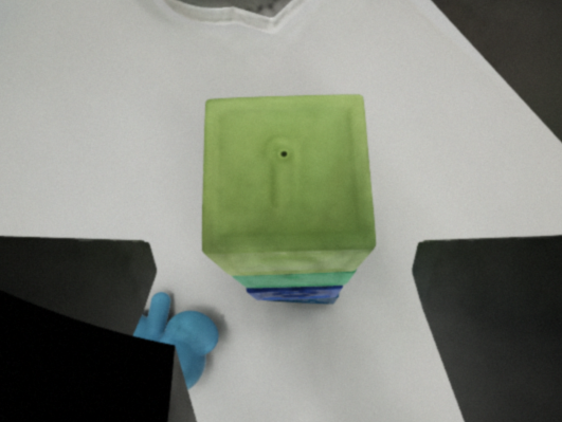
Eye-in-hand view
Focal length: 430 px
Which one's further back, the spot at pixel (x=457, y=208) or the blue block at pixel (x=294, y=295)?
spot at pixel (x=457, y=208)
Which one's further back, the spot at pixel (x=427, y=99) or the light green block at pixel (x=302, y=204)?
spot at pixel (x=427, y=99)
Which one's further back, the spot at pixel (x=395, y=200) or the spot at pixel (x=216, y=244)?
spot at pixel (x=395, y=200)
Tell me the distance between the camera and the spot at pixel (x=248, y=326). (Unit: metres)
0.335
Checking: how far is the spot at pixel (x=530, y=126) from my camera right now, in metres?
0.367
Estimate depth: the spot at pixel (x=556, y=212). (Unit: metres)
0.345
